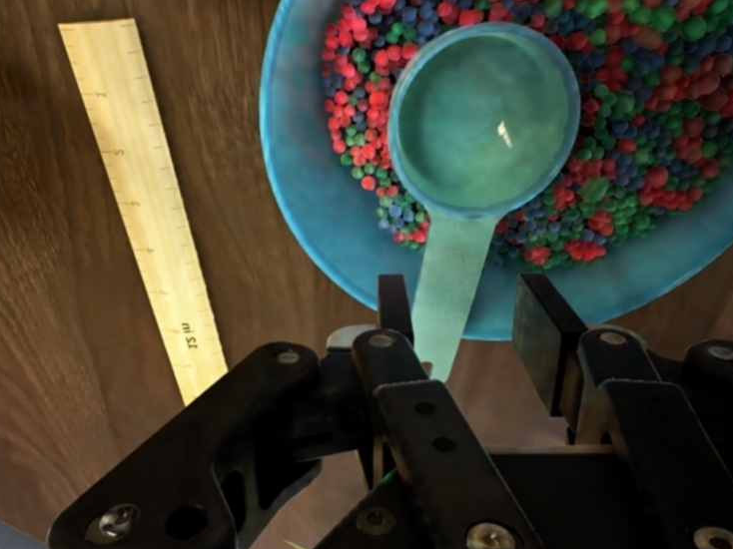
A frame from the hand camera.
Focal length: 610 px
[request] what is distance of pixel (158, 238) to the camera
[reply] approx. 11.3 inches
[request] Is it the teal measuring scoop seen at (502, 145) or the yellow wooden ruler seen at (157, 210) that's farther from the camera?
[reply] the yellow wooden ruler
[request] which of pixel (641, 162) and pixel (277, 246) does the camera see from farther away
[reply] pixel (277, 246)
